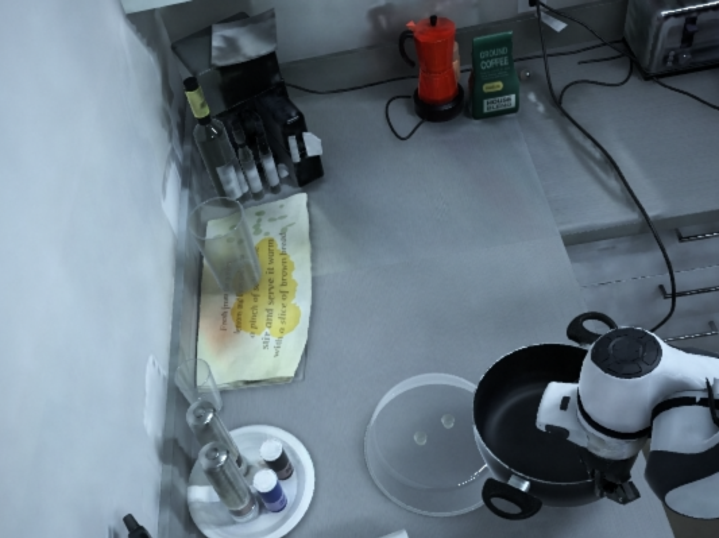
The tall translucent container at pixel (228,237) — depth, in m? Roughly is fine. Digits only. 1.5
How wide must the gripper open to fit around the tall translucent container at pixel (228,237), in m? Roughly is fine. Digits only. 0.1
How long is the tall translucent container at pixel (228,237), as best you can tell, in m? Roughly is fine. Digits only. 0.2
